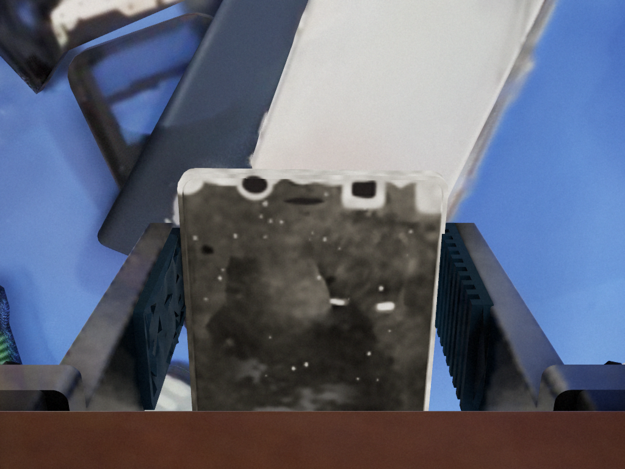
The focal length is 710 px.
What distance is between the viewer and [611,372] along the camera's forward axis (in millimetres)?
99

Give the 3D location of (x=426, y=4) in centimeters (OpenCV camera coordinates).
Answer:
(3.1, -6.2, 19.1)

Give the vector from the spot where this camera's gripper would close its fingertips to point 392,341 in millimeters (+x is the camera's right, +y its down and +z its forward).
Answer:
(20, 18, 1)

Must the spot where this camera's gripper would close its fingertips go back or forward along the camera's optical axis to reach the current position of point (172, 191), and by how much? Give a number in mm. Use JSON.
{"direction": "forward", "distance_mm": 49}

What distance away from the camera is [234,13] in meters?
0.199

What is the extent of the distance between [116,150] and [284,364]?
0.301 feet

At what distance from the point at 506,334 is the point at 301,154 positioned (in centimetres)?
10.3

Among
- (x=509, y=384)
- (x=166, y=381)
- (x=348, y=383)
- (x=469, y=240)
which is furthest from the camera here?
(x=166, y=381)

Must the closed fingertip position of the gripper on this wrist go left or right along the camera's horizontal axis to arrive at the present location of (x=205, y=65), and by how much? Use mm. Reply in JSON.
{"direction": "left", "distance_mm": 31}

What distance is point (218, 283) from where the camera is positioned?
167 millimetres

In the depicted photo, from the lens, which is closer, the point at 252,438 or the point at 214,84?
the point at 252,438

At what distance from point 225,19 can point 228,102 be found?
2.4 cm

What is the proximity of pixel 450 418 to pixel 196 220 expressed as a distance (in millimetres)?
91

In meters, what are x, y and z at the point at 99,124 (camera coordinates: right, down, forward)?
(-0.065, -0.034, 0.218)

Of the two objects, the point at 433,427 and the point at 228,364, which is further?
the point at 228,364

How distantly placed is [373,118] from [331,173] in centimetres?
5.3

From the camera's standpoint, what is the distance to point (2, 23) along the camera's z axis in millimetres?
205

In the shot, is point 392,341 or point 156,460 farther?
point 392,341

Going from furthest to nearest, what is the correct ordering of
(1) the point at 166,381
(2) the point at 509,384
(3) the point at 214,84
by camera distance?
1. (1) the point at 166,381
2. (3) the point at 214,84
3. (2) the point at 509,384

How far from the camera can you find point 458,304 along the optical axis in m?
0.144

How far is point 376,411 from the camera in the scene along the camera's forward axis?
0.086 m

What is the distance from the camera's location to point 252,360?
17.6 centimetres

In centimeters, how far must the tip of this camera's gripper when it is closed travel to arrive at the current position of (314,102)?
5.5

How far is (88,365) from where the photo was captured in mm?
113

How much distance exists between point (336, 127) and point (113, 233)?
0.080 meters

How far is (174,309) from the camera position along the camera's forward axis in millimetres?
158

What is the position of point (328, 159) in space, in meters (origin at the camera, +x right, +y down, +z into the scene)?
(0.005, -0.022, 0.209)
